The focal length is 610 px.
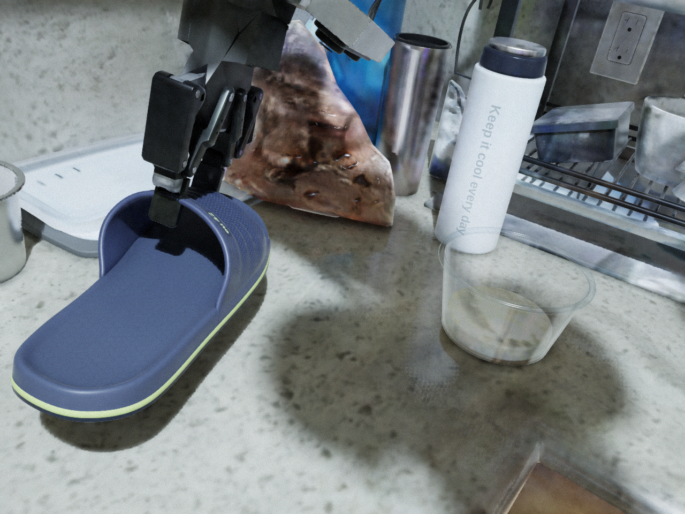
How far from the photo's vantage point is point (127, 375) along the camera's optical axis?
344 millimetres

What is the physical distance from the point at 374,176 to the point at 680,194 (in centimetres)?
33.0

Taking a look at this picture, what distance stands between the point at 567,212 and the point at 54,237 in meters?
0.61

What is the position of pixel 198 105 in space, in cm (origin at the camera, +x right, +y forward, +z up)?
(-9.1, 38.7, 9.6)

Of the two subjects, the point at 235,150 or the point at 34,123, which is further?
the point at 34,123

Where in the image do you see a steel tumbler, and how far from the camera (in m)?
(403, 121), 0.742 m

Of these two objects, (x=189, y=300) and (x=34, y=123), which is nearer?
(x=189, y=300)

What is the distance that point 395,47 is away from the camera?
2.350 feet

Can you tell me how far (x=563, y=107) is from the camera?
0.80m

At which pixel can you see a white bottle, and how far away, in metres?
(490,153), 0.626 metres

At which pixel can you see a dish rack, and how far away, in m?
(554,166), 0.686 m

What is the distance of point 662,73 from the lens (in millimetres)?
873

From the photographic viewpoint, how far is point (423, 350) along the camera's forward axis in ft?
1.72

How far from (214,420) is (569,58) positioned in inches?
31.20

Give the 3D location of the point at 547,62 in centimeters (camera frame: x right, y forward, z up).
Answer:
(30.4, 90.9, 28.8)

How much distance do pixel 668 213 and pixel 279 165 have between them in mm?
470

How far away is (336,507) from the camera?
1.239 feet

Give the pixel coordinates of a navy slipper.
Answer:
[188, 267]

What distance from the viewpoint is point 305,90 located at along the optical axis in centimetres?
74.9

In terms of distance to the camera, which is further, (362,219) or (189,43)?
(362,219)

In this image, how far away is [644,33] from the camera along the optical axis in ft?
2.83

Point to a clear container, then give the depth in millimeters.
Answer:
[498, 292], 589 millimeters
